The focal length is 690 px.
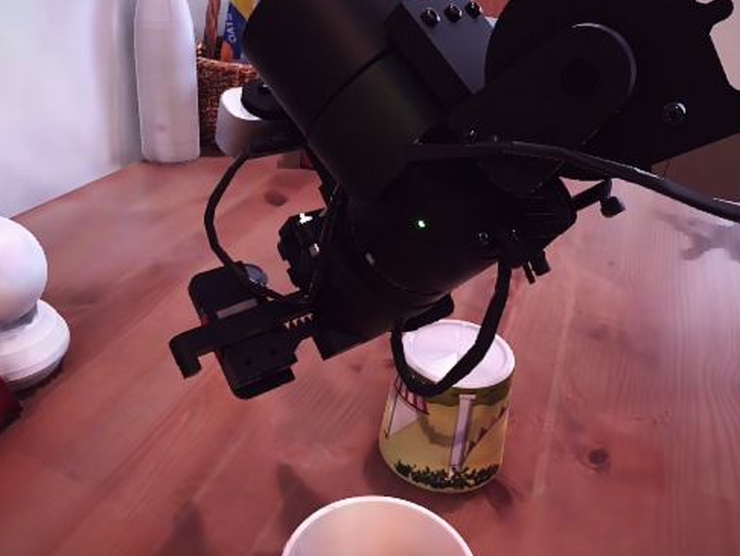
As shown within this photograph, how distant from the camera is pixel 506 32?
186 mm

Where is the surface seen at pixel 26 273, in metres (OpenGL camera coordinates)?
(-0.220, 0.003, -0.440)

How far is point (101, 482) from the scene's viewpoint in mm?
407

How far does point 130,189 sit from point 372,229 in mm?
607

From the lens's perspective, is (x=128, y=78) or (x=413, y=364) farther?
(x=128, y=78)

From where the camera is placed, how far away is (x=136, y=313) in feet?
1.849

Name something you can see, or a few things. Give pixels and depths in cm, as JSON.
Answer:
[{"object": "white drink bottle", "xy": [171, 57], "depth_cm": 78.5}]

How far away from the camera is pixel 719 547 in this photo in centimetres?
40.3

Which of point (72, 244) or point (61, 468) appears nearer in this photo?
point (61, 468)

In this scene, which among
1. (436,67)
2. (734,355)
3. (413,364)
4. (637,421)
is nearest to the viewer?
(436,67)

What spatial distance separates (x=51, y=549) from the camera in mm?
365

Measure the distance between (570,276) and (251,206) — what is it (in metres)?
0.350

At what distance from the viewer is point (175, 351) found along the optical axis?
0.276 m

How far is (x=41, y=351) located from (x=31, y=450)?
0.232 ft

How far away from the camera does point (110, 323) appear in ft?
1.796

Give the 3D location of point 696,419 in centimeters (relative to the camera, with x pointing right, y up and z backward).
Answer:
(24.1, -10.4, -50.5)

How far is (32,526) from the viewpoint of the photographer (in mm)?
376

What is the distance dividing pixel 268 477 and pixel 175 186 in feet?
1.530
